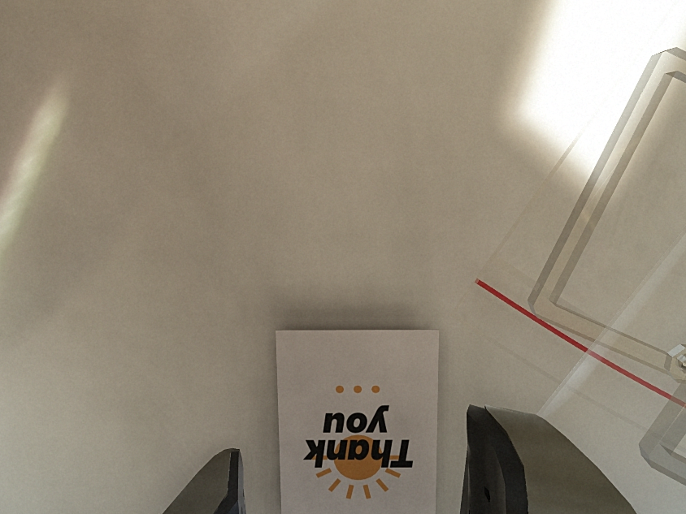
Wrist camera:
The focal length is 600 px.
<question>Figure out the depth difference between the white printed card at pixel (x=329, y=483) and the closer point at (x=463, y=493)
Give it in cm.</question>
<answer>3.1</answer>
<question>Figure out the depth difference between the point at (x=436, y=345) and the closer point at (x=594, y=478)
Give it in cm.</question>
<answer>5.1</answer>
<question>Tell me the distance from the viewpoint to the point at (x=384, y=459). Give it in cm.</question>
<answer>13.8</answer>
<question>From the white printed card at pixel (x=329, y=483), how far is the point at (x=384, y=459) (cm)?</question>
<answer>1.4</answer>
<question>Camera-to-point at (x=309, y=422) range (cm)?</question>
<answer>13.7</answer>
